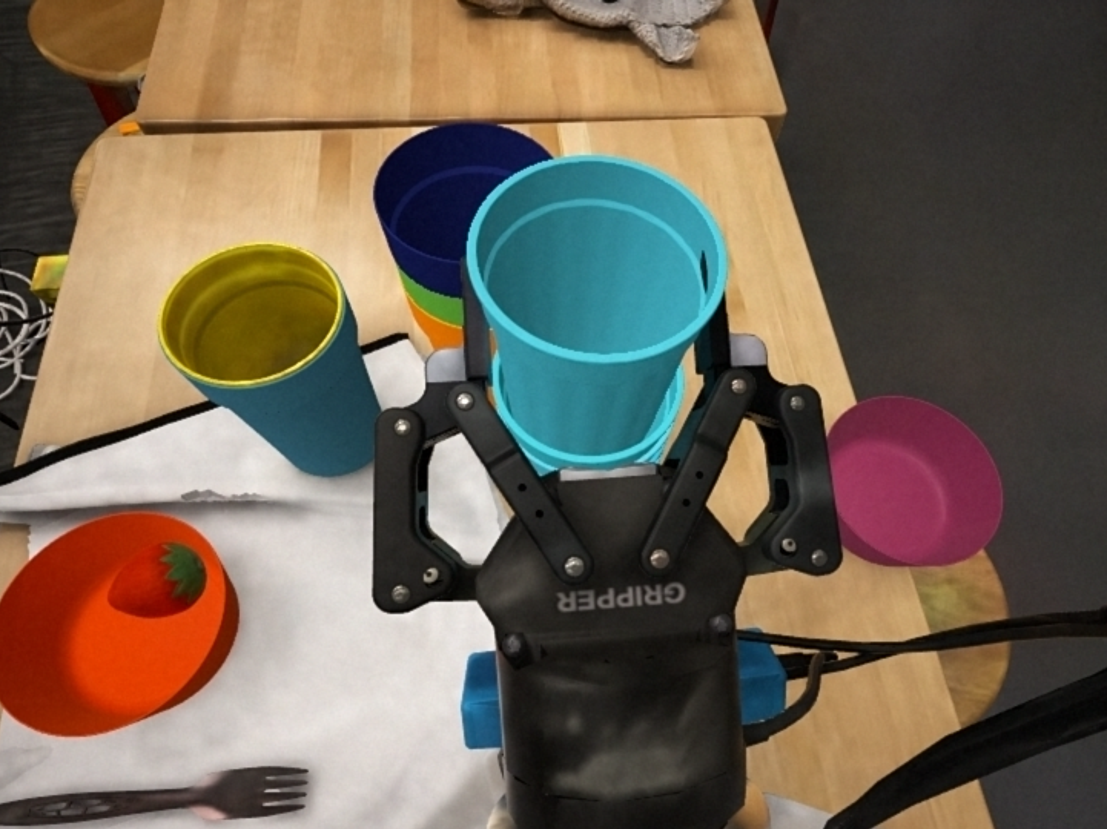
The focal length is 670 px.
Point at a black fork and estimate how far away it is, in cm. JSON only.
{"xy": [238, 785], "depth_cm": 37.3}
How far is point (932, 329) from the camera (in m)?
1.798
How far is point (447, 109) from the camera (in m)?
0.614
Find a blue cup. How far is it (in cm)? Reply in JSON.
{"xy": [289, 416], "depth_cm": 35.1}
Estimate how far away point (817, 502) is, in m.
0.205
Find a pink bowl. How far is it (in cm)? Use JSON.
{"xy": [932, 467], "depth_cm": 48.4}
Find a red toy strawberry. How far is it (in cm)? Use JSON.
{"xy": [163, 591], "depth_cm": 37.4}
